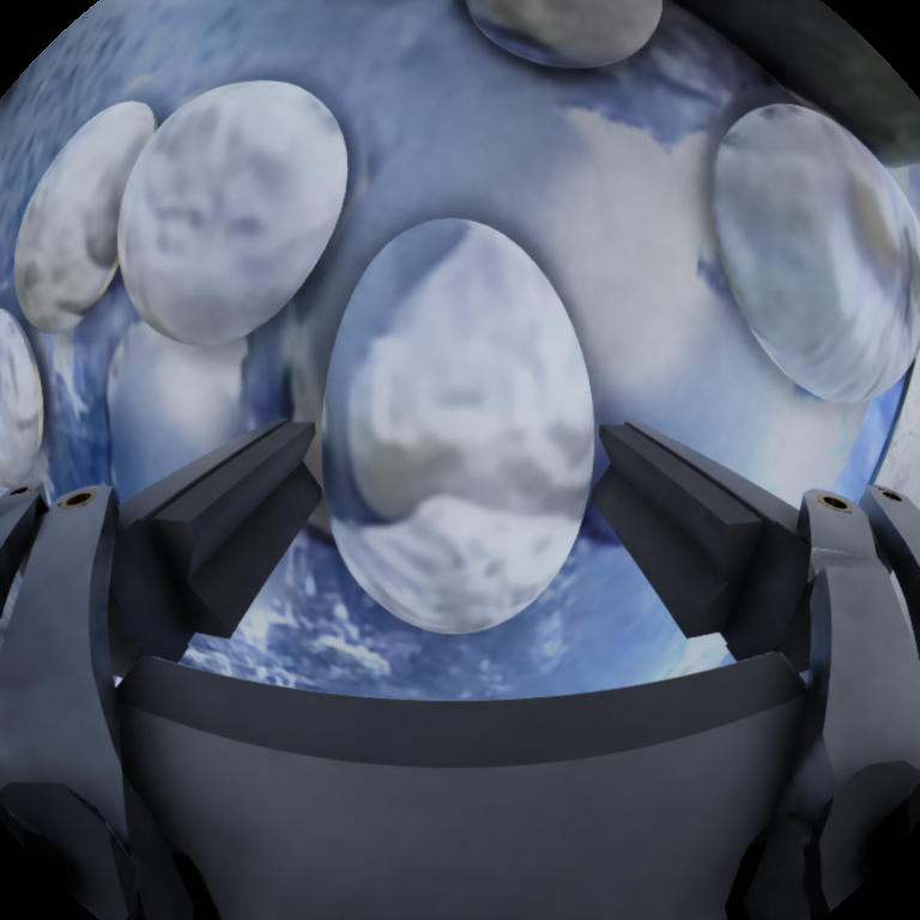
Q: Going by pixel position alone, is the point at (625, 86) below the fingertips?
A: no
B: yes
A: A
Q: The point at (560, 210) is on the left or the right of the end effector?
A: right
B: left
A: A
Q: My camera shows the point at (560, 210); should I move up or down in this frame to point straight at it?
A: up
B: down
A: A
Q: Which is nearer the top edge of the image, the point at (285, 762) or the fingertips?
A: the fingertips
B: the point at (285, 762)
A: A
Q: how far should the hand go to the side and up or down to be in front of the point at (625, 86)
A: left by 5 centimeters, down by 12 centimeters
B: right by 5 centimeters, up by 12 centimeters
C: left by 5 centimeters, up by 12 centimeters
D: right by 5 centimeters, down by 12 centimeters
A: B
